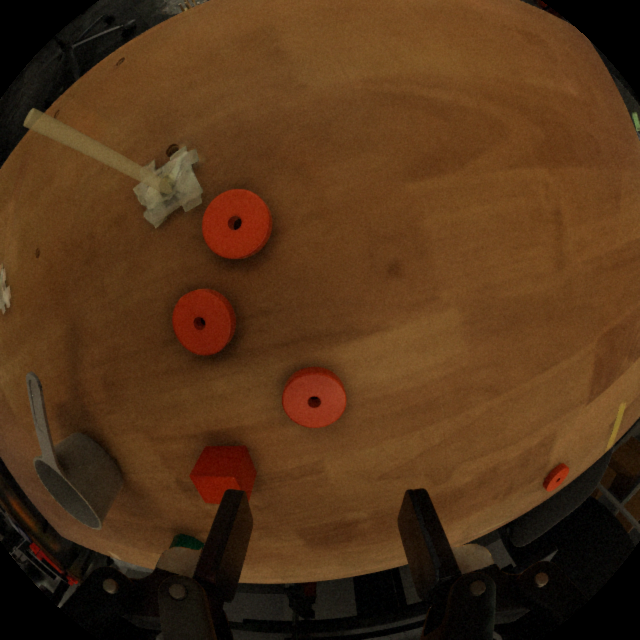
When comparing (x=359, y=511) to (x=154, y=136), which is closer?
(x=154, y=136)

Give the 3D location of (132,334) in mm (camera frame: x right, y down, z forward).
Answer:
(-125, 10, 148)

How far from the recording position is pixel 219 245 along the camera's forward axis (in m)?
0.127

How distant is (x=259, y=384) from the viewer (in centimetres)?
15.6

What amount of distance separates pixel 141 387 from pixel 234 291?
0.103 meters

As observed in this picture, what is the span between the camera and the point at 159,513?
0.628 feet

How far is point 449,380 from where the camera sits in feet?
0.514

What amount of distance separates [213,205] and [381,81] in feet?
0.416

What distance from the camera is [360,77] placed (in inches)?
4.49

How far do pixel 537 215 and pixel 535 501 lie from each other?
327mm

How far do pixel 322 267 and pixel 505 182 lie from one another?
0.134 meters

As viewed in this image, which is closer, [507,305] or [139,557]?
[507,305]

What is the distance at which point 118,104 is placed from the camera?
110 mm

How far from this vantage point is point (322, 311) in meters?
0.146

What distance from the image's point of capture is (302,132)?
123 millimetres

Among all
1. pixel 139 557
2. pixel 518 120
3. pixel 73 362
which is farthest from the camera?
pixel 139 557

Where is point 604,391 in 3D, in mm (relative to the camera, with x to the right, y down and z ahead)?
(315, 79, 167)
